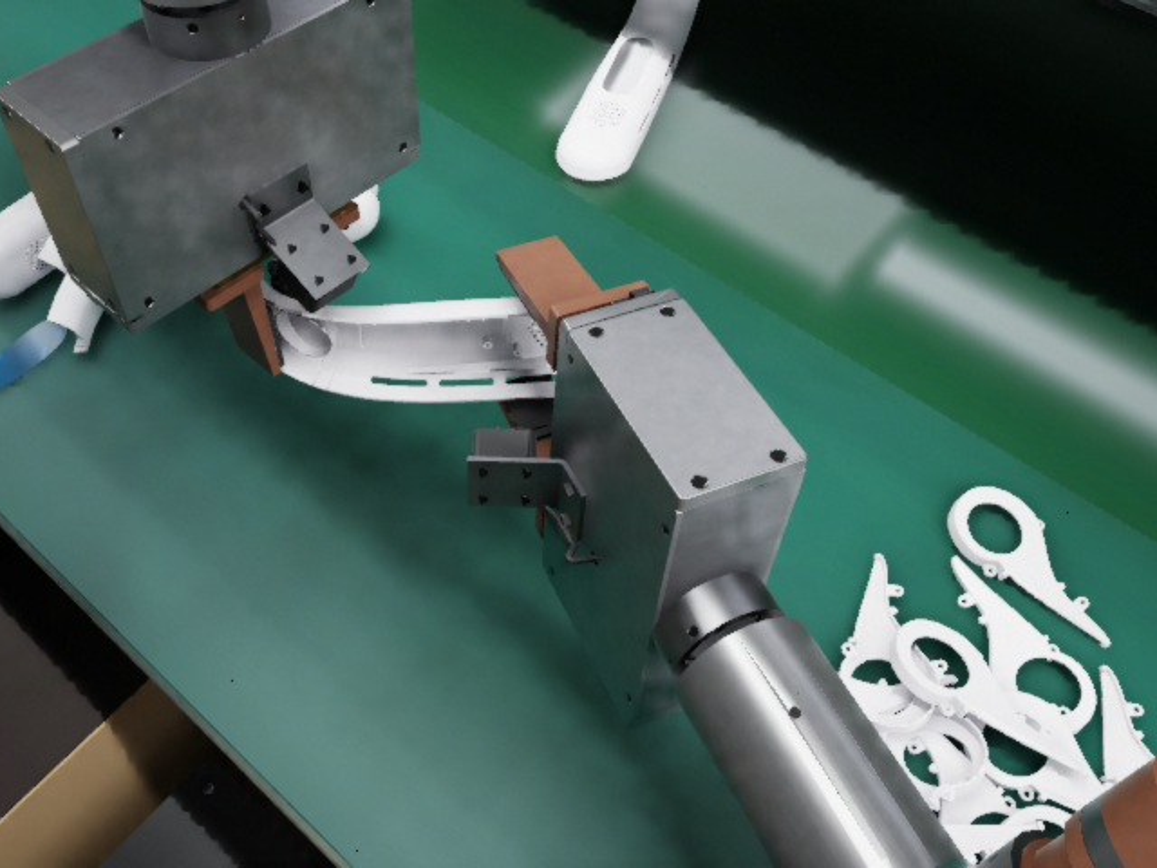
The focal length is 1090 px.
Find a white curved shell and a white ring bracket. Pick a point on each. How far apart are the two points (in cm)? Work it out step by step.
White curved shell: at (660, 24), depth ≈ 78.3 cm
White ring bracket: at (1024, 568), depth ≈ 55.1 cm
Offset in the image plane ≈ 38.9 cm
Depth offset = 78.3 - 55.1 = 23.2 cm
Total distance = sqrt(offset in the image plane^2 + depth offset^2) = sqrt(38.9^2 + 23.2^2) = 45.3 cm
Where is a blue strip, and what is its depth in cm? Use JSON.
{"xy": [2, 366], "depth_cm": 65.8}
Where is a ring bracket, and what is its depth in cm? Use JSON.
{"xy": [987, 698], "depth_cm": 50.0}
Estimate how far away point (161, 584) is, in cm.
57.9
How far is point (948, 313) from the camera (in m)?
0.668
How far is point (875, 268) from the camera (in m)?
0.689
